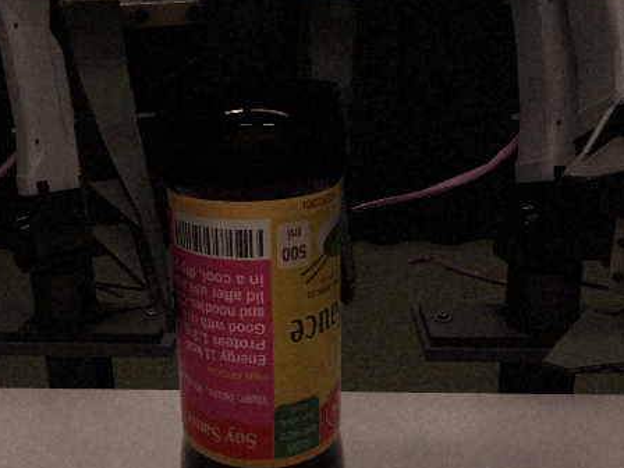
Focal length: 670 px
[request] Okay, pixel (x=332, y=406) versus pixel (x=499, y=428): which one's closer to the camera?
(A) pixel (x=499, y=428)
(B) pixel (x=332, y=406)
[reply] (B) pixel (x=332, y=406)
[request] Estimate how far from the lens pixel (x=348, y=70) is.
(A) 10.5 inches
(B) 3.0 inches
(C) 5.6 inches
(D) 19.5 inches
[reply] (A) 10.5 inches
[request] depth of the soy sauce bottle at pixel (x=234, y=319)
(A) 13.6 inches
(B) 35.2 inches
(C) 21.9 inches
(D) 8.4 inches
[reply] (D) 8.4 inches
